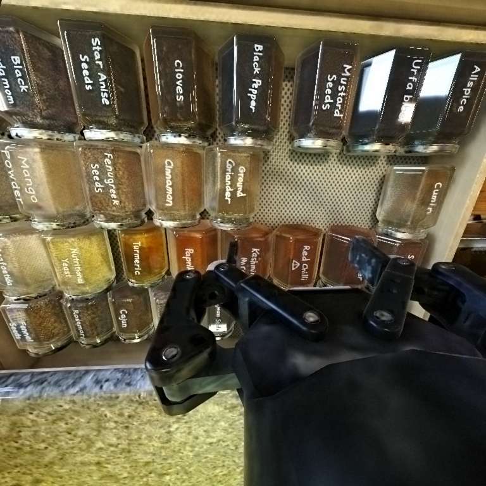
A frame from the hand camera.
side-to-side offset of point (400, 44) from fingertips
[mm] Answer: Right: 119 millimetres.
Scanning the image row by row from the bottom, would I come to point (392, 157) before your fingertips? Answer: Nope.
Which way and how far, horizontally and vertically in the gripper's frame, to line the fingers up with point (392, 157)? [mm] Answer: Right: 184 millimetres, then up: 59 millimetres.
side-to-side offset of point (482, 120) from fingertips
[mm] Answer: Right: 246 millimetres.
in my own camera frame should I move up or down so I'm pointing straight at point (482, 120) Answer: Up.
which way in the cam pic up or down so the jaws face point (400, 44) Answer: Up.
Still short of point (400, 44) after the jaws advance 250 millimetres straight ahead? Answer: Nope.
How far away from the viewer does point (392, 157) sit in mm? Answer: 308 millimetres.
